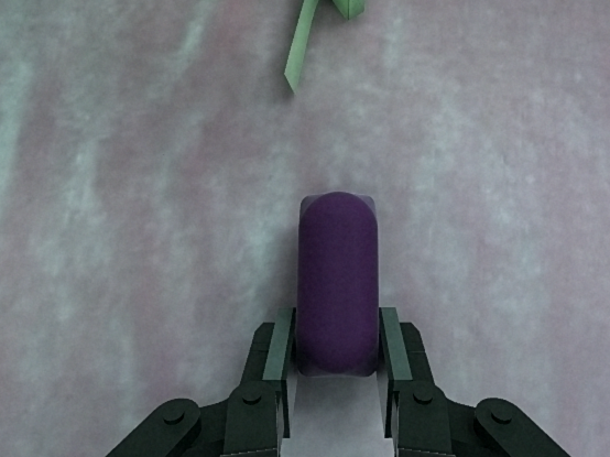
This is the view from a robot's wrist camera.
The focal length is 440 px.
How big is the sideways gap from the hand to the green strip at column 296, row 56, and which way?
=> left: 1.7 cm
vertical distance from gripper axis to the green strip at column 296, row 56 (end-effector frame)?
[A] down: 8.7 cm [B] up: 8.7 cm
=> [B] up: 8.7 cm
fingertips to the green strip at column 296, row 56, forward component along the approach axis only?
[A] 8.2 cm [B] 17.3 cm
=> [A] 8.2 cm
